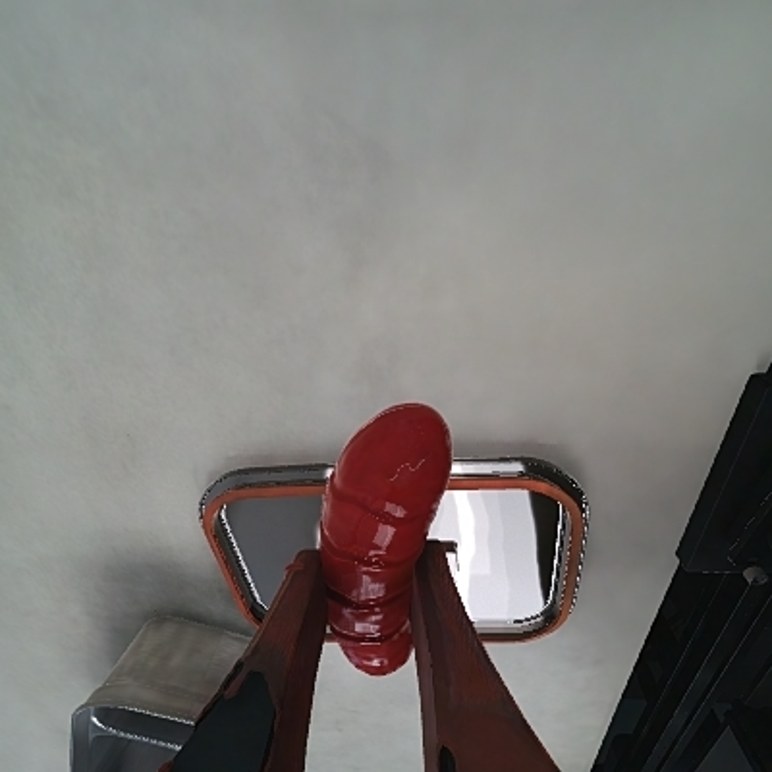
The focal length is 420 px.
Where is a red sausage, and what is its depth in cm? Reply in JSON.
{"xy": [373, 628], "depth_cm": 10.9}
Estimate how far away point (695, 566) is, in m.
0.238
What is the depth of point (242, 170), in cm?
16.2
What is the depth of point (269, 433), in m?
0.224
